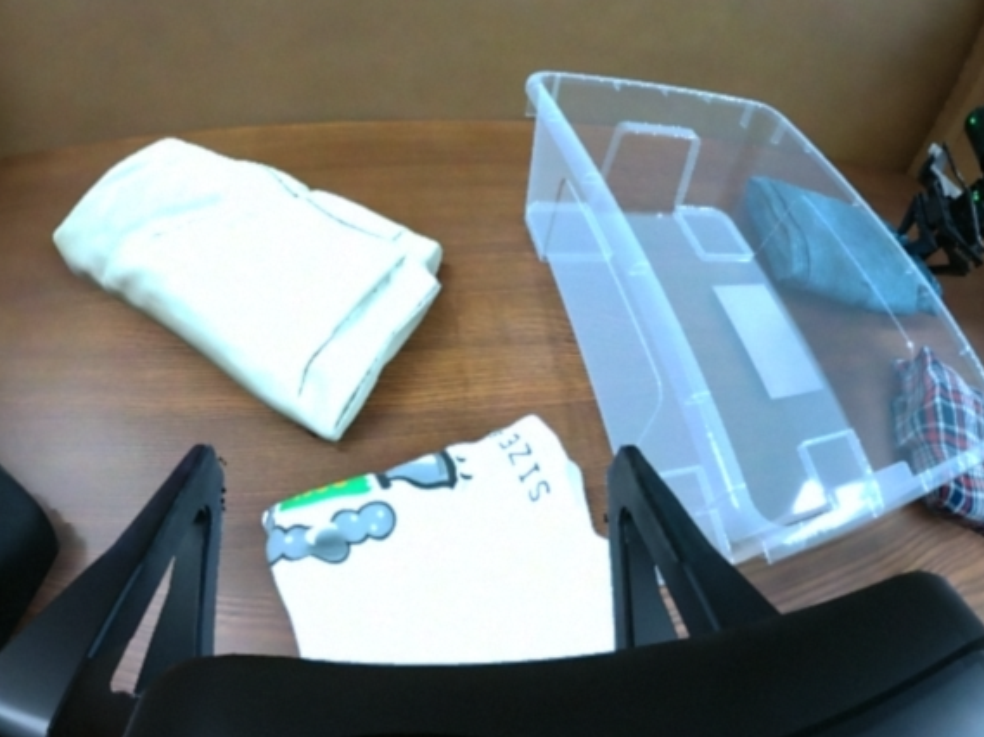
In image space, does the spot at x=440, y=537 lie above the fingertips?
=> Nope
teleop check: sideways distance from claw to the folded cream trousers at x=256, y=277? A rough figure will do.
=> 11cm to the left
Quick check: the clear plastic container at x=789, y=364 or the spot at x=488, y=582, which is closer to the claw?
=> The spot at x=488, y=582
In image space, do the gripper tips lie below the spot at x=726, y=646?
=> Nope
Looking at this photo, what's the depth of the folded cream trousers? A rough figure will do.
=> 37cm
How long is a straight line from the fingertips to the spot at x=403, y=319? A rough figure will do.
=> 24cm
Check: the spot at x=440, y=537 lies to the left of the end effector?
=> Nope
